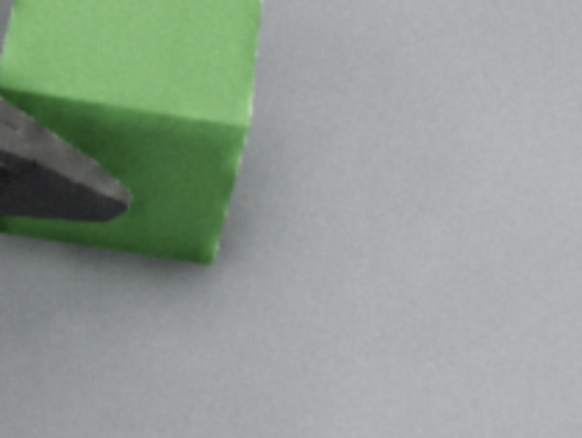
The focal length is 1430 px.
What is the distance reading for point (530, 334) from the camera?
15.39 inches

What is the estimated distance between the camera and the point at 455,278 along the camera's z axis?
0.397m

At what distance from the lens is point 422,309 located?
389 mm

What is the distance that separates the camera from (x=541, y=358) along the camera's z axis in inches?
15.23

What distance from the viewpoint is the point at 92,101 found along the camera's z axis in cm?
33.2

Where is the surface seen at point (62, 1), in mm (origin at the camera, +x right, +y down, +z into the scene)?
(-56, -53, 348)

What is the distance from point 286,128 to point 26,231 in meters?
0.085

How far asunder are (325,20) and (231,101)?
0.113m

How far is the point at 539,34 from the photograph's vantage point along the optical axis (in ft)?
1.501

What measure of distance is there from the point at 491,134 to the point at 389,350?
0.085 meters

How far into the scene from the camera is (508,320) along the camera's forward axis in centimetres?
39.2

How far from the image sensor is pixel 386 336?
1.252 ft

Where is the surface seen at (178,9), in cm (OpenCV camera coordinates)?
(-2.8, -5.2, 35.3)

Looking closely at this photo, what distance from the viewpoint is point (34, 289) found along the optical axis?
0.369 meters

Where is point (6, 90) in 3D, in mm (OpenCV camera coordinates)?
(-66, -30, 330)
